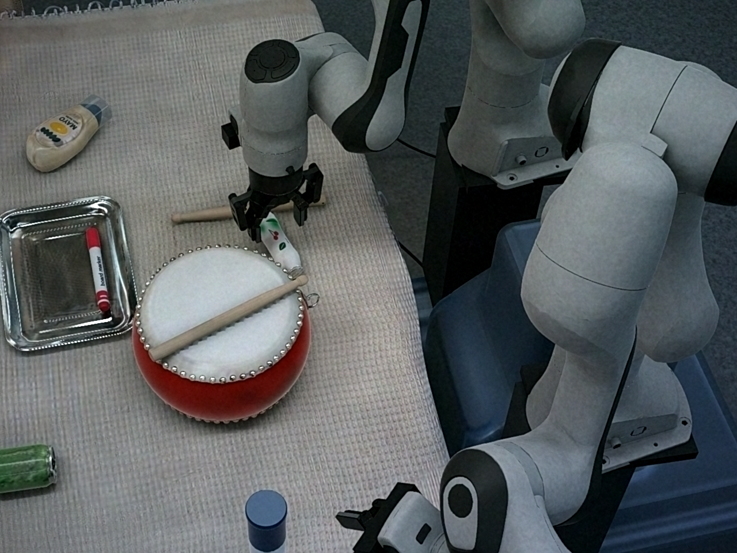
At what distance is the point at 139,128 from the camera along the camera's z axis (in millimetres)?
2055

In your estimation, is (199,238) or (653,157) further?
(199,238)

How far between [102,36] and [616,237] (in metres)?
1.31

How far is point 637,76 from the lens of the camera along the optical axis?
1.16 m

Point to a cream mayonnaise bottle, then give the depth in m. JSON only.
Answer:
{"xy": [50, 155], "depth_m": 1.960}

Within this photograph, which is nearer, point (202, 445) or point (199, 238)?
point (202, 445)

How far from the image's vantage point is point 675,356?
1432 millimetres

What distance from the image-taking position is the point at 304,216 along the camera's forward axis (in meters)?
1.87

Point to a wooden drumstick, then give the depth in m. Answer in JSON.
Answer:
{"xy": [269, 298], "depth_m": 1.690}

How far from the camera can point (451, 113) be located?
81.94 inches

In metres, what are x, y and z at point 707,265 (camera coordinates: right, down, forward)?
(0.759, -0.024, 2.884)

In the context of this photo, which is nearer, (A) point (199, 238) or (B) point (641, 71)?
(B) point (641, 71)

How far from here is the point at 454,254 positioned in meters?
2.15

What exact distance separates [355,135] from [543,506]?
0.58 m

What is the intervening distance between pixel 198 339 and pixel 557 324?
2.094 feet

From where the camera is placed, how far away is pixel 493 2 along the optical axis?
5.756 feet

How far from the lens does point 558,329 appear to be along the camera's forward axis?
1.15 m

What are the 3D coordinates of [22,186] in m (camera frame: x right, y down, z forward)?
(-0.529, -0.137, 1.971)

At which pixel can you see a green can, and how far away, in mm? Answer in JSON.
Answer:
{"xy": [14, 476], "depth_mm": 1629}

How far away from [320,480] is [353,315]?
0.27 meters
